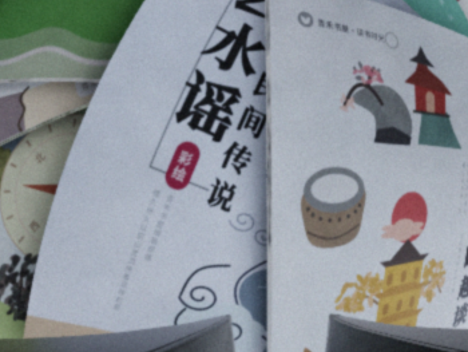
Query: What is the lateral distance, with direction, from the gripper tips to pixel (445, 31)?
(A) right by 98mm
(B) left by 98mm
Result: A
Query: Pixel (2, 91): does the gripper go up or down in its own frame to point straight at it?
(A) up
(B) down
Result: A
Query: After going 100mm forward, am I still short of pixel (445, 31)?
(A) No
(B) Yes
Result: A
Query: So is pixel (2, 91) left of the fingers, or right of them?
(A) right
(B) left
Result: B
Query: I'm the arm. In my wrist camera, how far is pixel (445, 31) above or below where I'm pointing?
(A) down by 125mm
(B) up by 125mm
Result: B
